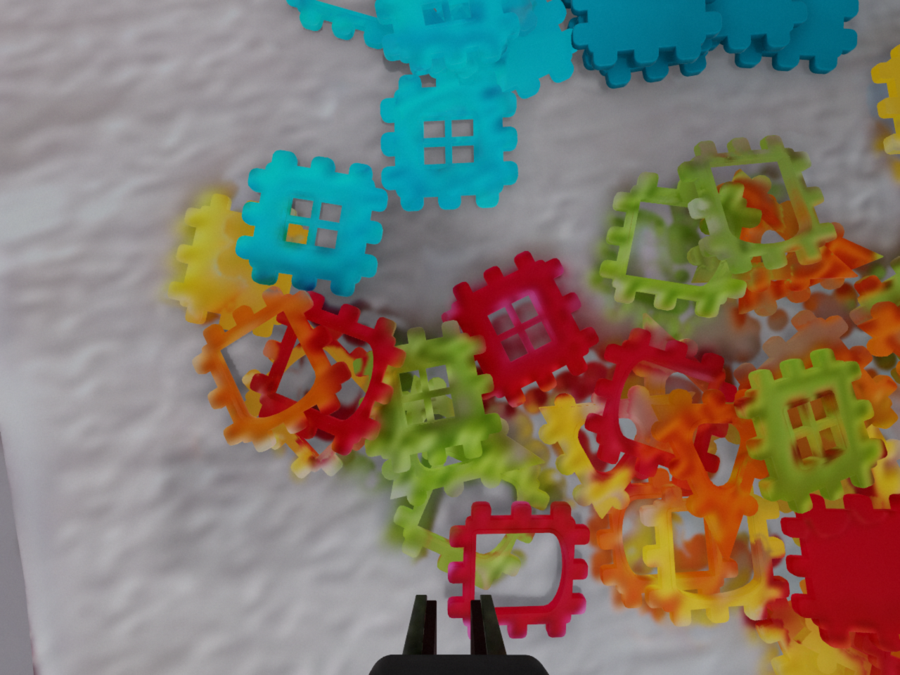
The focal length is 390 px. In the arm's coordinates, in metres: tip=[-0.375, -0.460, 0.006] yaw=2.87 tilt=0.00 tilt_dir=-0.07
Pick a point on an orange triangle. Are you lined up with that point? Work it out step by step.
Orange triangle: pixel (678, 427)
Spot straight below the gripper: (453, 580)
Gap right in the image ~ 0.084 m
Gap up in the image ~ 0.060 m
Image right, in the arm's axes = (cos(yaw), sin(yaw)) = (cos(2.87), sin(2.87)) = (-0.963, 0.268)
Image up, in the arm's axes = (-sin(yaw), cos(yaw)) = (-0.268, -0.963)
Move = gap right * image right + gap up * image up = 0.084 * (-0.963, 0.268) + 0.060 * (-0.268, -0.963) = (-0.097, -0.035) m
Goal = tip + move = (-0.375, -0.460) + (-0.097, -0.035) = (-0.472, -0.495) m
Length of the move = sqrt((-0.097)**2 + (-0.035)**2) = 0.103 m
Lined up (within 0.02 m)? 0.103 >= 0.02, so no
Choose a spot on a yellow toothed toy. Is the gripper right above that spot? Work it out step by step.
Yellow toothed toy: pixel (607, 489)
Spot straight below the gripper: (453, 580)
Gap right in the image ~ 0.060 m
Gap up in the image ~ 0.034 m
Image right, in the arm's axes = (cos(yaw), sin(yaw)) = (cos(2.87), sin(2.87)) = (-0.963, 0.268)
Image up, in the arm's axes = (-sin(yaw), cos(yaw)) = (-0.268, -0.963)
Move = gap right * image right + gap up * image up = 0.060 * (-0.963, 0.268) + 0.034 * (-0.268, -0.963) = (-0.067, -0.017) m
Goal = tip + move = (-0.375, -0.460) + (-0.067, -0.017) = (-0.442, -0.477) m
Length of the move = sqrt((-0.067)**2 + (-0.017)**2) = 0.069 m
Lined up (within 0.02 m)? 0.069 >= 0.02, so no
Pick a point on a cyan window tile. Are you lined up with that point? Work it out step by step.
Cyan window tile: pixel (346, 273)
Spot straight below the gripper: (453, 580)
Gap right in the image ~ -0.043 m
Gap up in the image ~ 0.119 m
Image right, in the arm's axes = (cos(yaw), sin(yaw)) = (cos(2.87), sin(2.87)) = (-0.963, 0.268)
Image up, in the arm's axes = (-sin(yaw), cos(yaw)) = (-0.268, -0.963)
Move = gap right * image right + gap up * image up = -0.043 * (-0.963, 0.268) + 0.119 * (-0.268, -0.963) = (0.010, -0.126) m
Goal = tip + move = (-0.375, -0.460) + (0.010, -0.126) = (-0.365, -0.586) m
Length of the move = sqrt(0.010**2 + (-0.126)**2) = 0.126 m
Lined up (within 0.02 m)? 0.126 >= 0.02, so no
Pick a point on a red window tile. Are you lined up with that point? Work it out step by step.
Red window tile: pixel (541, 284)
Spot straight below the gripper: (453, 580)
Gap right in the image ~ 0.036 m
Gap up in the image ~ 0.115 m
Image right, in the arm's axes = (cos(yaw), sin(yaw)) = (cos(2.87), sin(2.87)) = (-0.963, 0.268)
Image up, in the arm's axes = (-sin(yaw), cos(yaw)) = (-0.268, -0.963)
Move = gap right * image right + gap up * image up = 0.036 * (-0.963, 0.268) + 0.115 * (-0.268, -0.963) = (-0.065, -0.101) m
Goal = tip + move = (-0.375, -0.460) + (-0.065, -0.101) = (-0.440, -0.561) m
Length of the move = sqrt((-0.065)**2 + (-0.101)**2) = 0.120 m
Lined up (within 0.02 m)? 0.120 >= 0.02, so no
